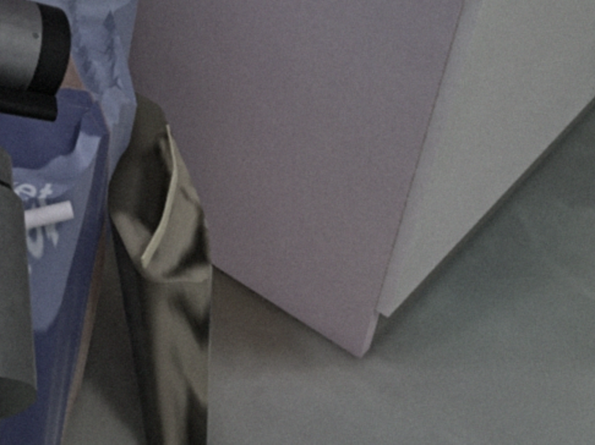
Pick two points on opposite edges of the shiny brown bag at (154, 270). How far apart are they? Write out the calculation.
Actual size ≈ 7.0 cm
Endpoints: (118, 276), (211, 261)
Size in the image = √((211 - 118)² + (276 - 261)²) = 94 px
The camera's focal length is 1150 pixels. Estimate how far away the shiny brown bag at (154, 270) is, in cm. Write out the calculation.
Depth = focal length × actual size / size in the image = 1150 × 7.0 / 94 = 85.6 cm
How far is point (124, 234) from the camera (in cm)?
81.5
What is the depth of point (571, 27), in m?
1.08
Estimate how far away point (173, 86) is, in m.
1.07
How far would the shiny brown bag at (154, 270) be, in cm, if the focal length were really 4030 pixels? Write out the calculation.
Depth = focal length × actual size / size in the image = 4030 × 7.0 / 94 = 300.1 cm
